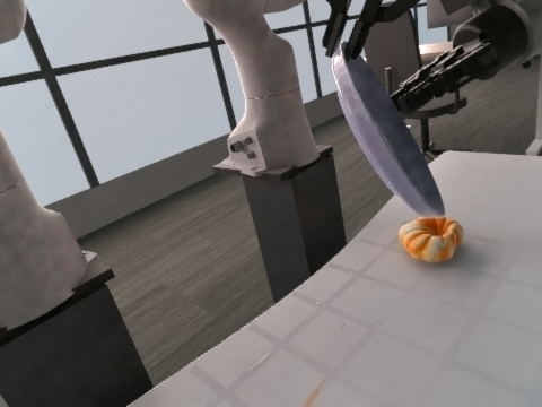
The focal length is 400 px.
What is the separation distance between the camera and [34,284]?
47.0cm

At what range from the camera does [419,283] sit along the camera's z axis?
0.560 meters

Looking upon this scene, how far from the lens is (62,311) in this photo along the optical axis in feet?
1.599

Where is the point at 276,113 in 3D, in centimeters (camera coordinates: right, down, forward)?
(1.1, -16.7, 73.7)

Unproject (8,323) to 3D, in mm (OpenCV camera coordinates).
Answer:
(-284, 131, 459)

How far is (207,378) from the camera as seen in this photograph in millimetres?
492

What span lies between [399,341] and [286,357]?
140mm

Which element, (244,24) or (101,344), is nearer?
(101,344)

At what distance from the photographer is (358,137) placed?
1.066 feet

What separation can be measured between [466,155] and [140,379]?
872 millimetres

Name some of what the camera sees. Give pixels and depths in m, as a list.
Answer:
- purple plate (377, 115): 0.450 m

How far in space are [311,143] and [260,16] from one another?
0.807 ft

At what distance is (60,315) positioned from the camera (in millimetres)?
486

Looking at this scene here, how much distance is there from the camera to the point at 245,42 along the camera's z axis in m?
0.688

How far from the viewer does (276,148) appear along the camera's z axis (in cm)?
75.5

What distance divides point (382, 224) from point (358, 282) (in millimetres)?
185

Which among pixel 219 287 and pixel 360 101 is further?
pixel 219 287
